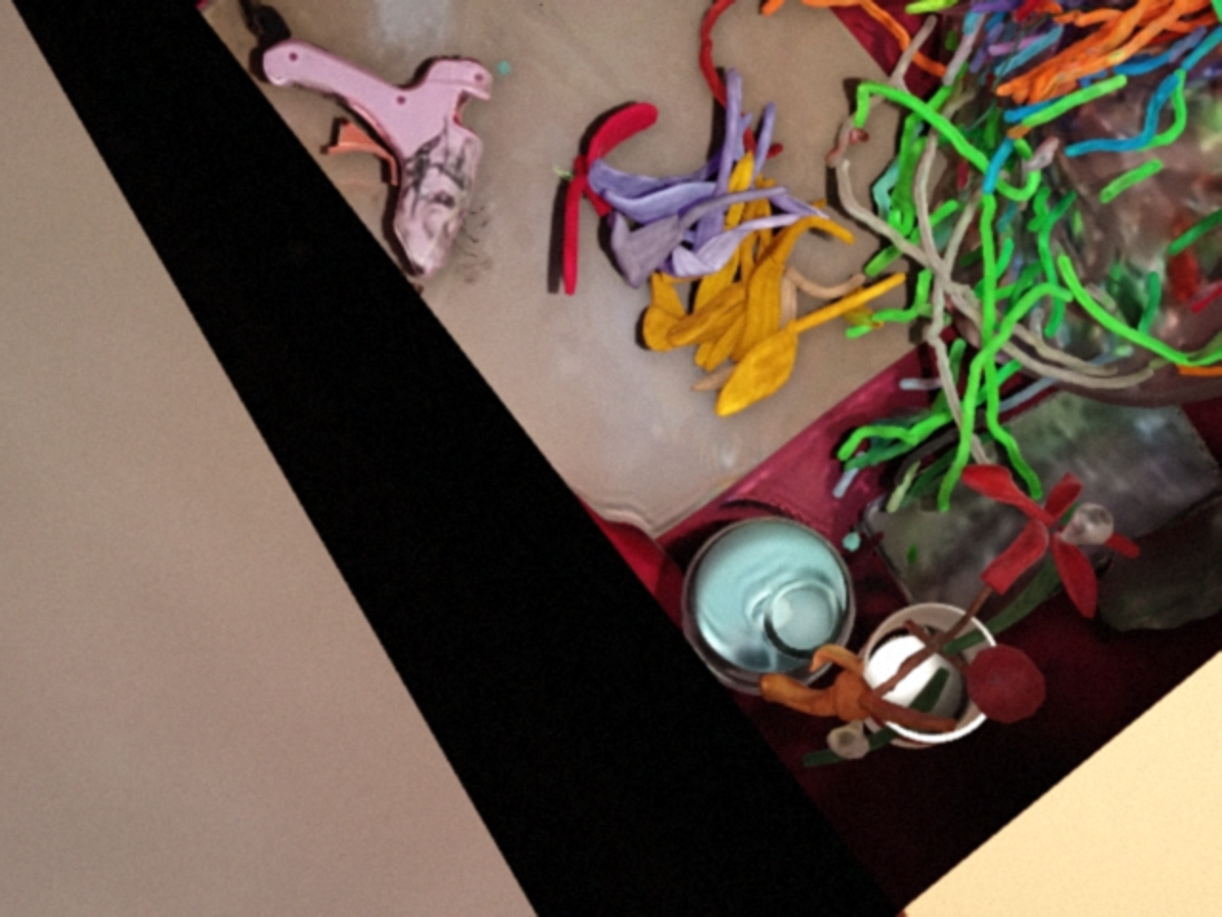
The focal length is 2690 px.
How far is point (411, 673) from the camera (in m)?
2.039
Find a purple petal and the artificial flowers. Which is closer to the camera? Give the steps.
Purple petal: pixel (684, 262), depth ≈ 128.3 cm
Artificial flowers: pixel (1012, 694), depth ≈ 107.3 cm
Comparison: 107.3 < 128.3
Closer to the camera: artificial flowers
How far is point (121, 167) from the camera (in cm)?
210.1
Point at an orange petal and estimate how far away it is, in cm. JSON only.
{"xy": [758, 295], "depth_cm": 129.0}
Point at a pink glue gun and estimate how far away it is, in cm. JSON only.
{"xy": [424, 230], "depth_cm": 129.6}
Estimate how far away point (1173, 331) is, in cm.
125.2
